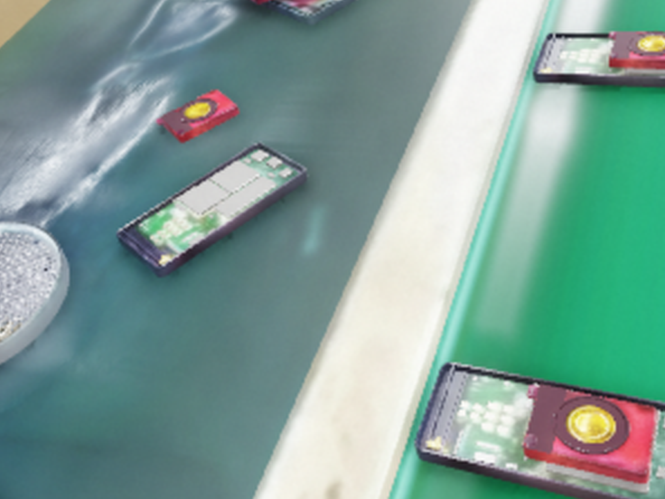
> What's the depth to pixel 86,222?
I'd say 57.4 cm.
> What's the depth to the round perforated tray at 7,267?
I'd say 54.3 cm.
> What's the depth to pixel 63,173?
I'd say 62.0 cm.
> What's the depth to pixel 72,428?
I'd say 45.3 cm.
